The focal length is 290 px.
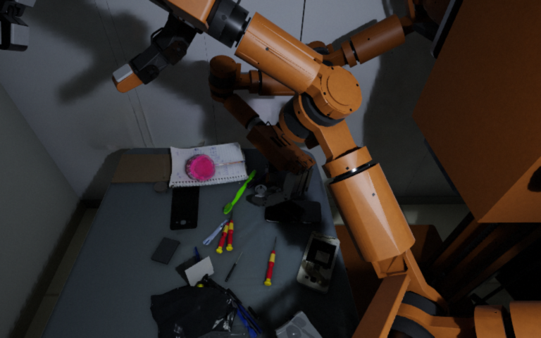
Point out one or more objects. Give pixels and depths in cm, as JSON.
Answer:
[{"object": "open phone", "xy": [323, 259], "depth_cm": 69.8}, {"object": "black phone panel", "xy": [189, 201], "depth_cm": 80.9}, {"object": "black plastic bag", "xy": [203, 303], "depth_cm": 58.0}]

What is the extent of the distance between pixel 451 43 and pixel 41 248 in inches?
65.43

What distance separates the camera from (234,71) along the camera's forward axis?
73.1 cm

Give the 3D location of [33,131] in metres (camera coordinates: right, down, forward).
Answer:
(-1.018, -0.162, 1.266)

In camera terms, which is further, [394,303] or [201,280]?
[201,280]

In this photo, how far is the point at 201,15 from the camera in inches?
10.22

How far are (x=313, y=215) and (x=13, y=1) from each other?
0.676 m

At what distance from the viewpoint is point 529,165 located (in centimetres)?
38.7

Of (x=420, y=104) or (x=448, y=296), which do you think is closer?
(x=420, y=104)

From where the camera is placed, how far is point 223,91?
0.763 m

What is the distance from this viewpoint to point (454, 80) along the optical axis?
0.534 metres

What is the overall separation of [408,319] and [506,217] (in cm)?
28.9

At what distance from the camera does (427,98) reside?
2.020 feet

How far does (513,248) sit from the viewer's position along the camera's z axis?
0.707m

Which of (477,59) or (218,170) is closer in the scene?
(477,59)

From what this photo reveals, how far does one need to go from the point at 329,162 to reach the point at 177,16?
25.8 centimetres

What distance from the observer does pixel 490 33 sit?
0.451 m

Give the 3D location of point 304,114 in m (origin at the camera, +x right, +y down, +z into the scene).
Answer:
(0.043, -0.068, 0.368)
